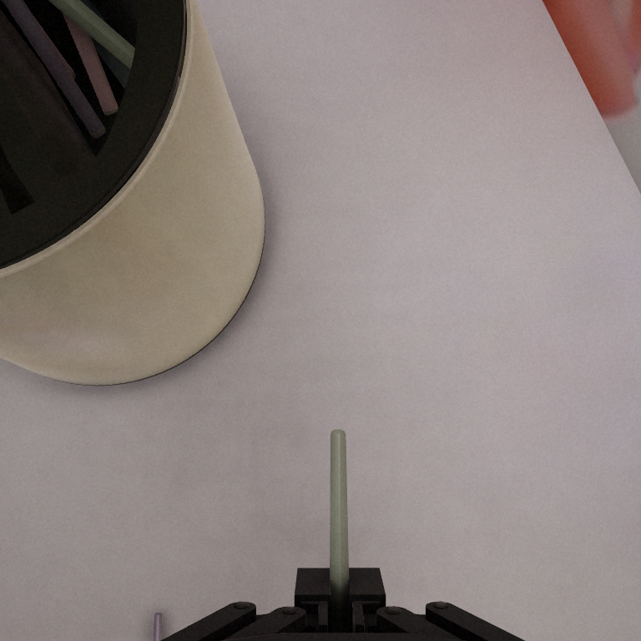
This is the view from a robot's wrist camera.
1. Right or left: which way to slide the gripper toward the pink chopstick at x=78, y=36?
The answer is left.
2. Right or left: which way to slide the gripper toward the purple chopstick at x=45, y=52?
The answer is left.
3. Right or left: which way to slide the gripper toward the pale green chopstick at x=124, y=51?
The answer is left.
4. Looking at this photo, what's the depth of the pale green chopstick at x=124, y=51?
Estimated at 305 mm.
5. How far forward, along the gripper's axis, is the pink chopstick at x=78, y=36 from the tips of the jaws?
Around 105 mm to go.
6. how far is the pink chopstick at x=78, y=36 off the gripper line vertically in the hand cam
About 176 mm up.
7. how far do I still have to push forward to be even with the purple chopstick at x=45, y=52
104 mm more.
